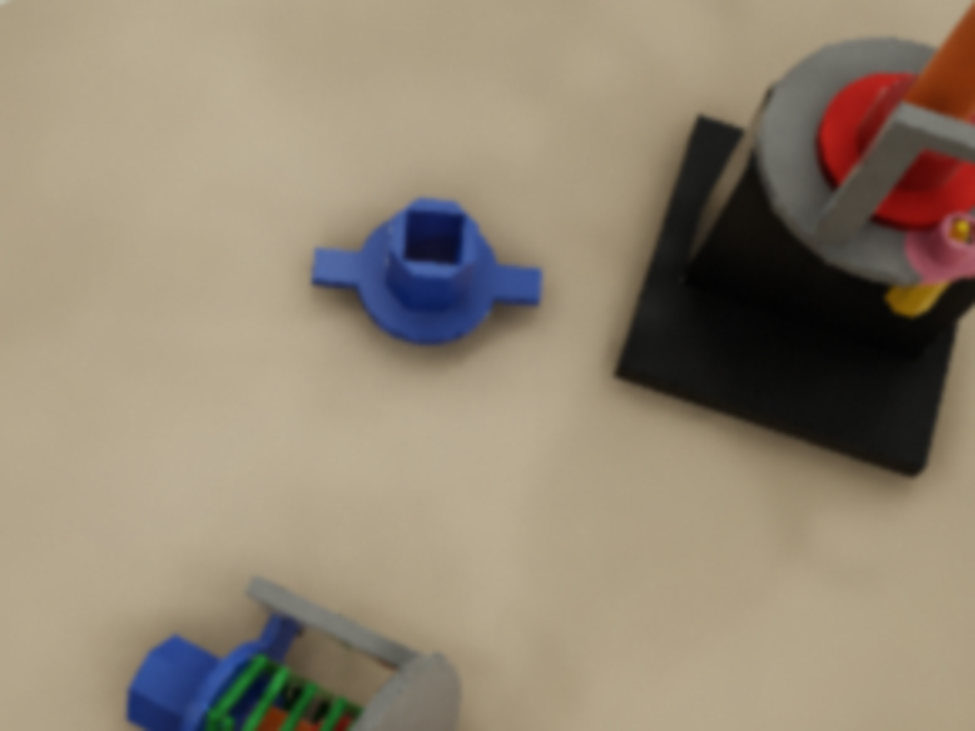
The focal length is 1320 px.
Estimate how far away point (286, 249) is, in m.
0.367
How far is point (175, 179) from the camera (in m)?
0.373
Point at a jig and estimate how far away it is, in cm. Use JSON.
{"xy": [701, 333], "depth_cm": 35.4}
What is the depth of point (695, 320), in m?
0.355
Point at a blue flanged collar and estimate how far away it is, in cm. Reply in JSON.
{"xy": [457, 276], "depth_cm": 33.7}
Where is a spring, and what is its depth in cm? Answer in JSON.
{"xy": [249, 729], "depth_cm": 28.3}
